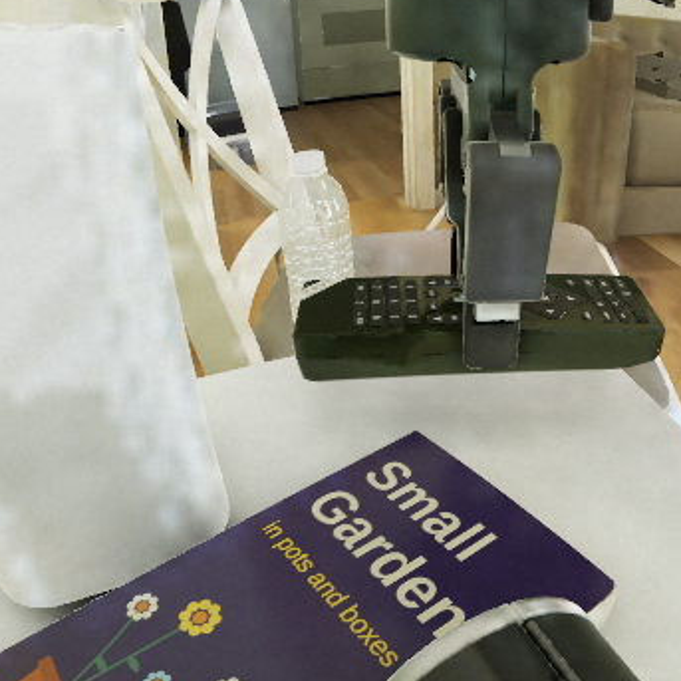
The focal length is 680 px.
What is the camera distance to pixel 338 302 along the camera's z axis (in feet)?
0.98

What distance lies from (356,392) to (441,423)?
4.9cm

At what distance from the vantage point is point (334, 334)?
0.904 feet

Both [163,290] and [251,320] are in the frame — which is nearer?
[163,290]

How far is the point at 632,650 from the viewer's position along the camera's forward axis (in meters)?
0.19

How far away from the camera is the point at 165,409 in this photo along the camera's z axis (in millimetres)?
207

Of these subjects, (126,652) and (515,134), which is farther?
(515,134)

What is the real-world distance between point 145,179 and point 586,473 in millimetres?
205

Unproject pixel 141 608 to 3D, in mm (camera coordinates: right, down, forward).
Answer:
(-65, 81, 196)

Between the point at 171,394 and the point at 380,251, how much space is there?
673 millimetres

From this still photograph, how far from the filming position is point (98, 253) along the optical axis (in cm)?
17.5

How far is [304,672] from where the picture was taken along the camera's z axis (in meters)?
0.17

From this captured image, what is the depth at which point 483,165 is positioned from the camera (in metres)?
0.19

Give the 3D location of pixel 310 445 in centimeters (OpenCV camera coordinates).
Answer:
(-1.4, 4.7, 30.0)

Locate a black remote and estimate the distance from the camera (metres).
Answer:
[356, 332], 0.276 metres

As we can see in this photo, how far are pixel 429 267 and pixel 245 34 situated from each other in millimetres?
369

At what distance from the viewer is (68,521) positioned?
0.21m
